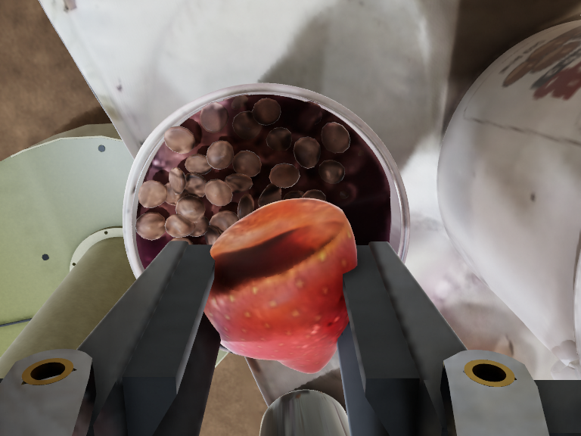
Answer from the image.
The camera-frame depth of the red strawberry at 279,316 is 113 mm.
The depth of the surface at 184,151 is 171 mm.
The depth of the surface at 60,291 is 827 mm.
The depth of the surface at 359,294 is 105 mm.
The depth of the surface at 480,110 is 281 mm.
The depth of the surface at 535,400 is 64 mm.
